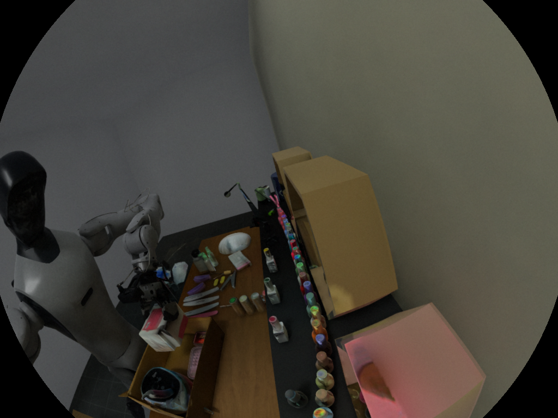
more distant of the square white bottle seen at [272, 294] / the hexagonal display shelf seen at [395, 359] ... The square white bottle.
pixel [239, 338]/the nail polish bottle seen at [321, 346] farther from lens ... Pixel [239, 338].
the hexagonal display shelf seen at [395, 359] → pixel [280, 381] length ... 25.9 centimetres.
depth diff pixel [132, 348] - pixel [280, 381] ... 19.6 centimetres.
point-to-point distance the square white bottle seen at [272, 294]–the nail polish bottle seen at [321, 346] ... 18.8 centimetres.
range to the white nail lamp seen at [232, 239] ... 105.7 centimetres.
